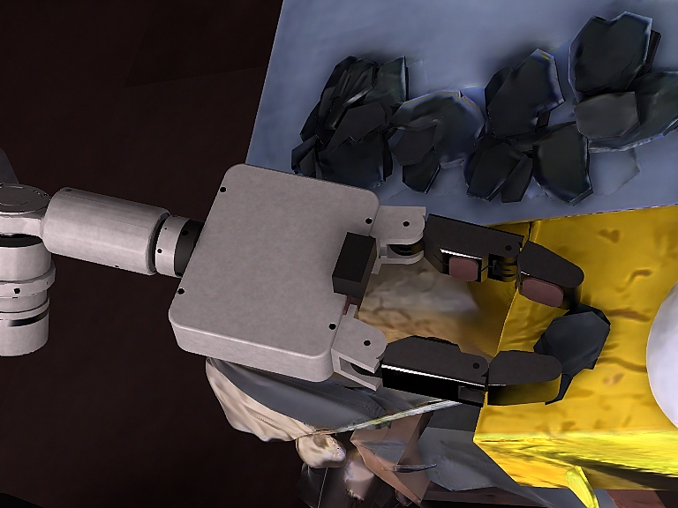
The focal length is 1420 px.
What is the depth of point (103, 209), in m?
1.098
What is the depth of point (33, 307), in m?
1.151
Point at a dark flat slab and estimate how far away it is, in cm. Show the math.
Position in the image: (486, 171)
Opposite edges: (474, 197), (511, 146)
Size in the image = sqrt((511 - 474)**2 + (197 - 146)**2) = 63 px
Actual size ~ 5.4 cm
Distance from the camera = focal length * actual size / size in the image = 1420 * 5.4 / 63 = 121.7 cm
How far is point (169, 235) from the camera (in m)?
1.086
